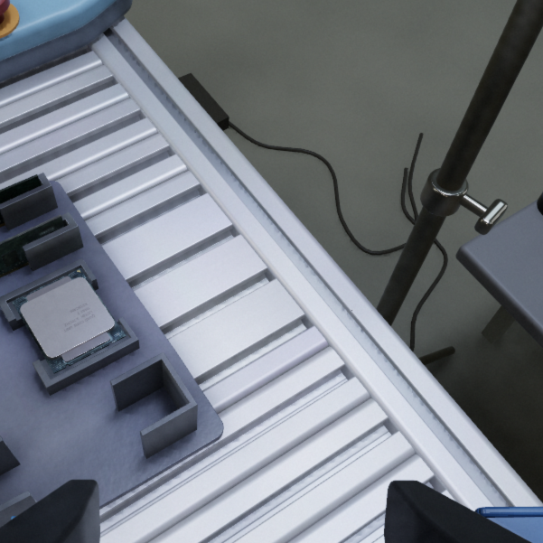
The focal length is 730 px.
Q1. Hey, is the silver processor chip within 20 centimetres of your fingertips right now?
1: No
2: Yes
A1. 1

